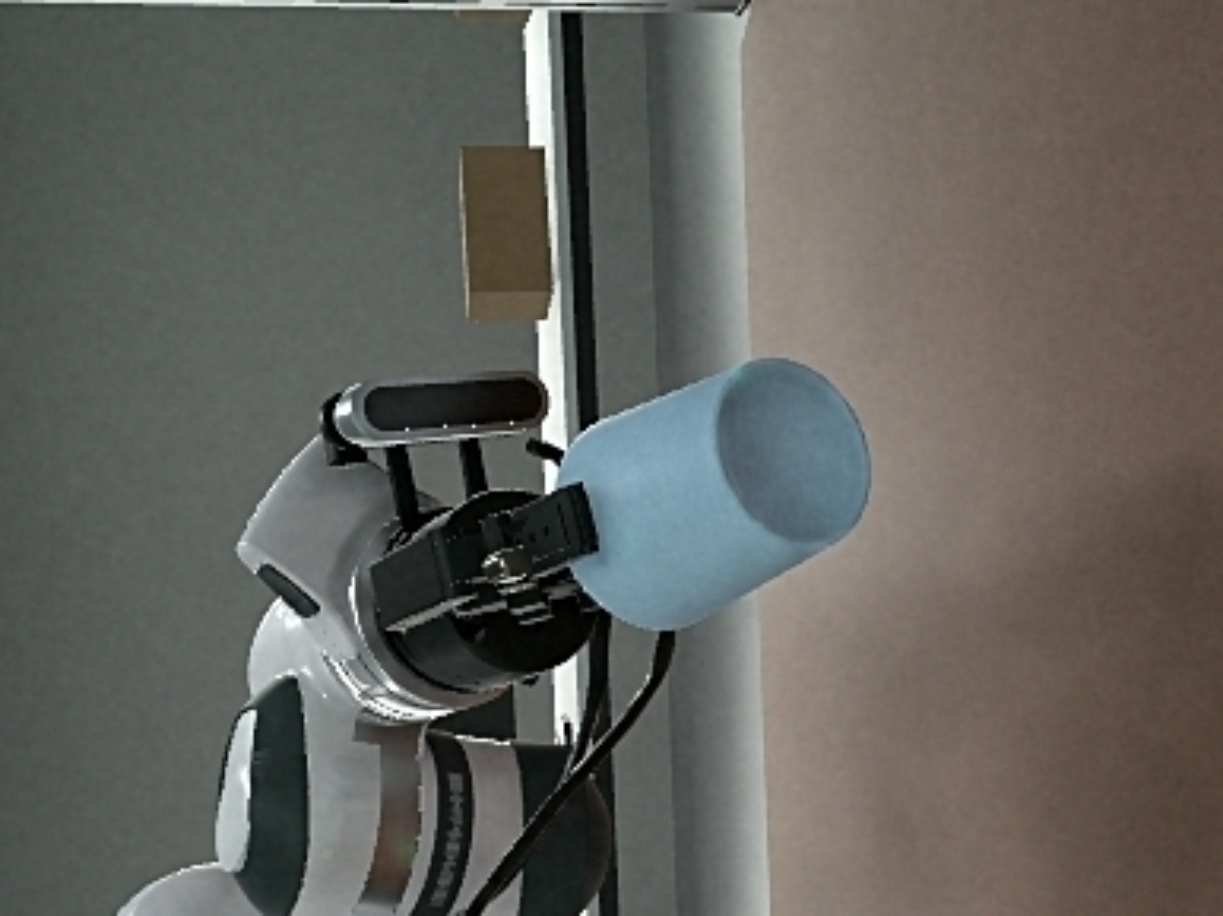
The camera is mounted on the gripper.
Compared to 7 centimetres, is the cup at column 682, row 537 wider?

Yes

